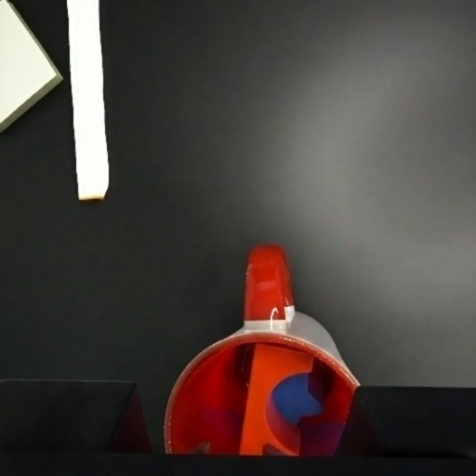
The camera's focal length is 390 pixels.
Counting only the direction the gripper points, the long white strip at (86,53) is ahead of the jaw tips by 21 centimeters.
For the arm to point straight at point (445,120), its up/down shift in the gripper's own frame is 11 centimeters up.
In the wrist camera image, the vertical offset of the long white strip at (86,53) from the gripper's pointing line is 15 centimeters up.
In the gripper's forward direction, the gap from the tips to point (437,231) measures 13 centimeters.
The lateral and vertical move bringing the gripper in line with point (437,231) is 13 centimeters right and 4 centimeters up.
